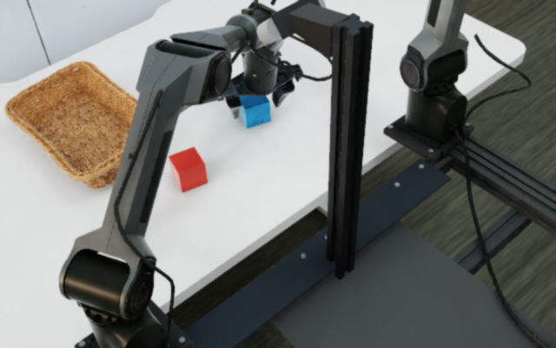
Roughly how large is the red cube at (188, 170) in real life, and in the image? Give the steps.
True size ≈ 6.8 cm
Edges: (181, 151), (195, 187)
Apparent size = √((195 − 181)² + (187 − 151)²) = 39 px
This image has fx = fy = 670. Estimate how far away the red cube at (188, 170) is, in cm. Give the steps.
Depth = focal length × true size ÷ apparent size = 670 × 6.8 ÷ 39 = 116.8 cm
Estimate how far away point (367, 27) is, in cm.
68.6
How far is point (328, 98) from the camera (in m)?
1.330
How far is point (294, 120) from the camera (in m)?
1.289
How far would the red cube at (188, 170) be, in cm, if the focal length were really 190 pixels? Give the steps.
Depth = focal length × true size ÷ apparent size = 190 × 6.8 ÷ 39 = 33.1 cm
